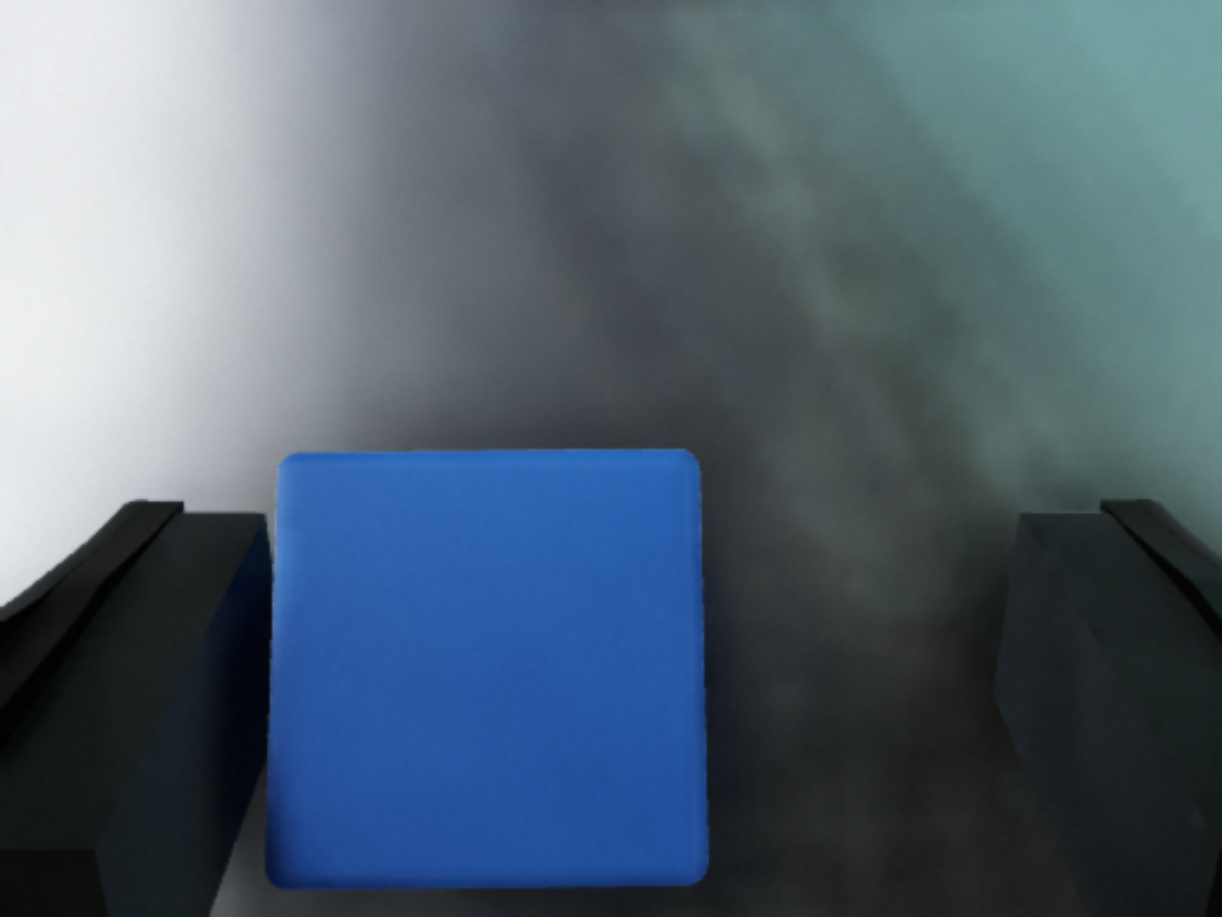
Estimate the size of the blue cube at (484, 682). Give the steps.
True size ≈ 3.3 cm
Opposite edges: (482, 451), (487, 888)
Size in pixels = √((487 − 482)² + (888 − 451)²) = 437 px
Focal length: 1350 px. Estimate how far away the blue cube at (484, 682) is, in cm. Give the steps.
Distance from the camera = focal length × true size ÷ size in pixels = 1350 × 3.3 ÷ 437 = 10.2 cm
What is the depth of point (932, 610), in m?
0.14
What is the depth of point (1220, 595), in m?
0.11
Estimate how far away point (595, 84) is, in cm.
14.9
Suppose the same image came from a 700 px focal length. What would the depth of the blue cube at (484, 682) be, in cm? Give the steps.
Distance from the camera = focal length × true size ÷ size in pixels = 700 × 3.3 ÷ 437 = 5.3 cm
